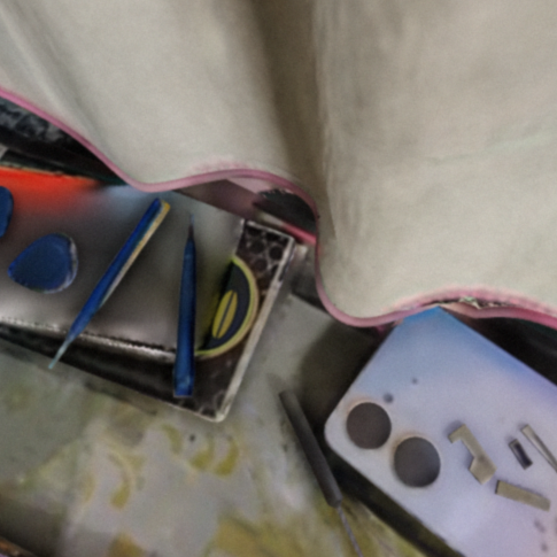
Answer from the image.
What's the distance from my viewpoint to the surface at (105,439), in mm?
Its depth is about 182 millimetres.

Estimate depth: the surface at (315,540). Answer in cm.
15.8 centimetres from the camera.

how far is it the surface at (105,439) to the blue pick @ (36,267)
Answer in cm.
Close to 8.8 centimetres.

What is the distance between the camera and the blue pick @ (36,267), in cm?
About 21.0 centimetres from the camera.

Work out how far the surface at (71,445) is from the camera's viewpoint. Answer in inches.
7.2 inches from the camera.

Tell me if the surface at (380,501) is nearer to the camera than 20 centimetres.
Yes

